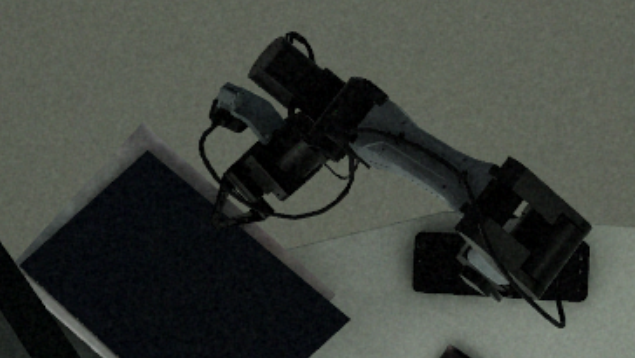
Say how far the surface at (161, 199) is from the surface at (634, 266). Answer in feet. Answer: 1.8ft.
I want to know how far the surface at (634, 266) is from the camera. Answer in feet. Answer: 10.1ft.
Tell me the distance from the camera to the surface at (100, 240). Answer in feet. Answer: 9.6ft.
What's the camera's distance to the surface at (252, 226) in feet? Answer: 9.7ft.
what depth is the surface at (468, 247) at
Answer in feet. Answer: 9.6ft.
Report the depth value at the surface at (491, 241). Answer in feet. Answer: 8.6ft.
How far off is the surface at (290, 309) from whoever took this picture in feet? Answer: 9.6ft.
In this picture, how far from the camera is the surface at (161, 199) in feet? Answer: 9.6ft.
